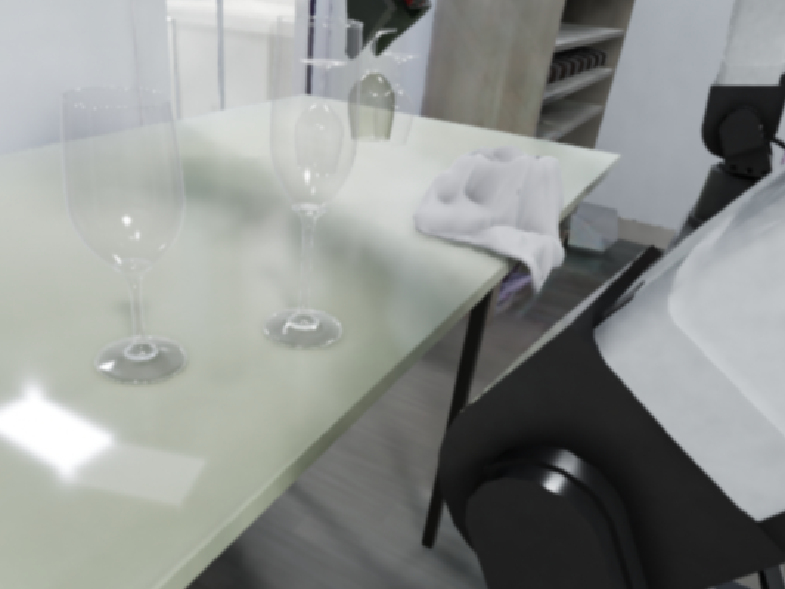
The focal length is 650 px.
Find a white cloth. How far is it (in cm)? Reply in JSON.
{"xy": [481, 197], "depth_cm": 63.4}
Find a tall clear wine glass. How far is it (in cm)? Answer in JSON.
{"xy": [310, 183], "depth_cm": 38.0}
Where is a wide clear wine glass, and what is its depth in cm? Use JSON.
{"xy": [145, 220], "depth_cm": 33.2}
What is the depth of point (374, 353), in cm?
43.6
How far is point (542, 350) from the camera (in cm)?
14.2
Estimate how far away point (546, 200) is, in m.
0.624
